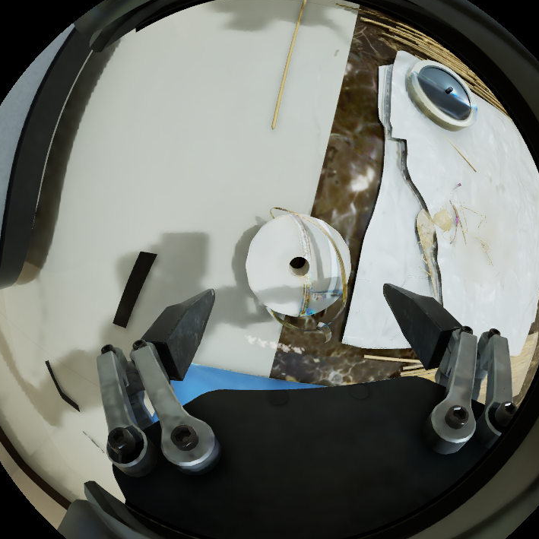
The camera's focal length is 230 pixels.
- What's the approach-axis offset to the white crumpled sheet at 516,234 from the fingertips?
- about 0.074 m
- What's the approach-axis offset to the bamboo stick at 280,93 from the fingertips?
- about 0.103 m
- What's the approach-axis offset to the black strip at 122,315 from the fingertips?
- about 0.059 m
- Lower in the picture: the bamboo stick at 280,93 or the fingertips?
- the fingertips
